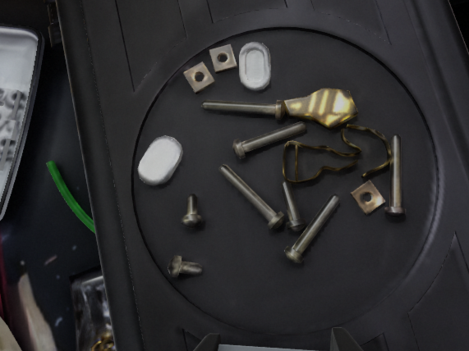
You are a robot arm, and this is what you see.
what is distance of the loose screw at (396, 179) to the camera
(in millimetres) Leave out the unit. 123
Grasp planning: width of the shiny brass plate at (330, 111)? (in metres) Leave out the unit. 0.012
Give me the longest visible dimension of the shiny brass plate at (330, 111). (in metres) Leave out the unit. 0.017
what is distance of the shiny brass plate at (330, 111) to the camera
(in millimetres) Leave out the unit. 127
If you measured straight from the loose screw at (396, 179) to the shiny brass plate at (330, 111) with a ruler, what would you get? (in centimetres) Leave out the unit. 2.7
